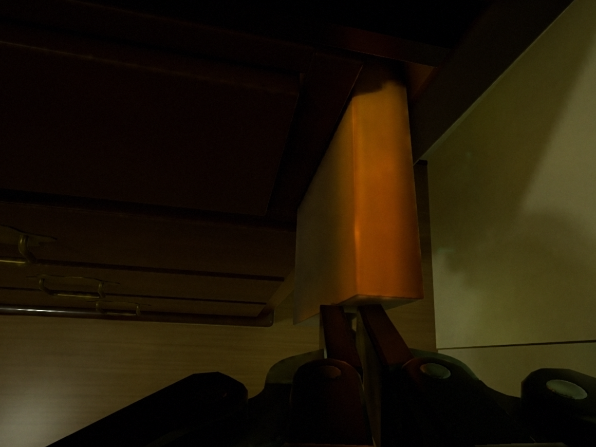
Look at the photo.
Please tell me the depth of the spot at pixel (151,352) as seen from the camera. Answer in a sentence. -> The distance from the camera to the spot at pixel (151,352) is 76.0 cm.
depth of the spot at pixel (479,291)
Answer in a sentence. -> The spot at pixel (479,291) appears at a camera distance of 74.9 cm.
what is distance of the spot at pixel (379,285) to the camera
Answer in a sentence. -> The estimated depth of the spot at pixel (379,285) from the camera is 9.0 cm.
